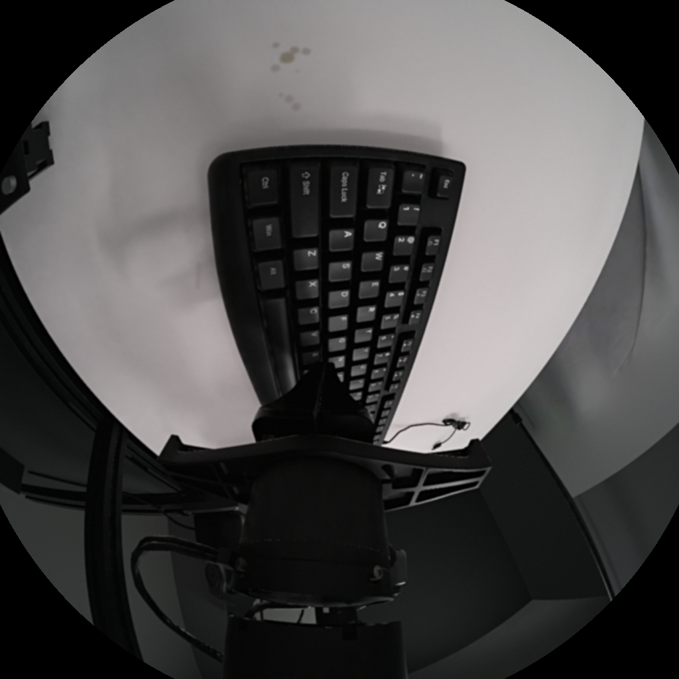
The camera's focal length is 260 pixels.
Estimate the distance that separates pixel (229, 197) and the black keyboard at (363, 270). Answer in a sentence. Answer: My estimate is 0.083 m.
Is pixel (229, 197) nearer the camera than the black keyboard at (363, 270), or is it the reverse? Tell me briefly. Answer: Closer: pixel (229, 197)
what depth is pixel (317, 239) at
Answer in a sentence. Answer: Pixel (317, 239) sits about 0.131 m away.
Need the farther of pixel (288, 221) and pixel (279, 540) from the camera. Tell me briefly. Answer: Farther: pixel (288, 221)
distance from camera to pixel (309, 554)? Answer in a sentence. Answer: I'd say 0.055 m.
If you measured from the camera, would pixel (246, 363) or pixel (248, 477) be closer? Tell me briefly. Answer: Pixel (248, 477), I think.
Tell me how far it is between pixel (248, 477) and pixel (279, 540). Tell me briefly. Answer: ~0.045 m
